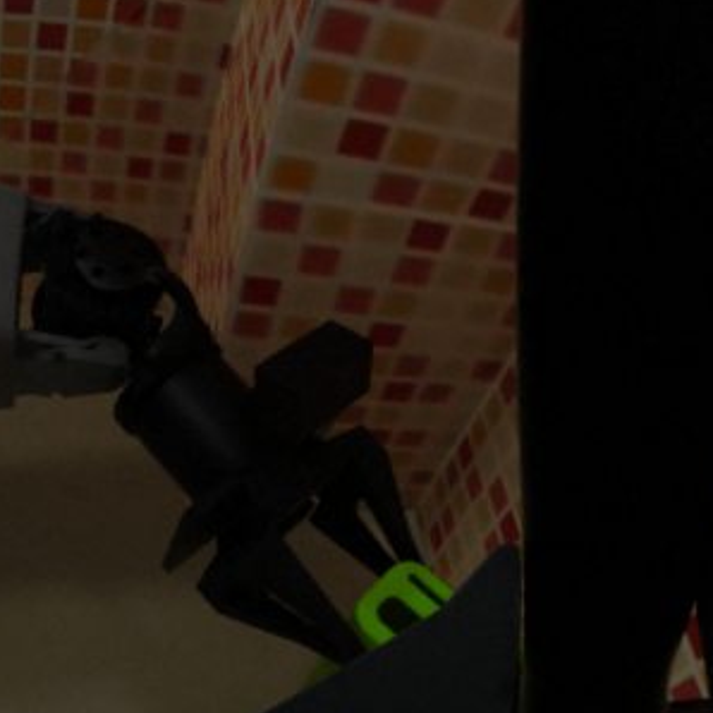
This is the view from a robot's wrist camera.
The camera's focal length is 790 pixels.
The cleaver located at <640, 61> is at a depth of 6.5 cm.
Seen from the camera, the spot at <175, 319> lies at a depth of 35.3 cm.
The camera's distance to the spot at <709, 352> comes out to 7.5 cm.
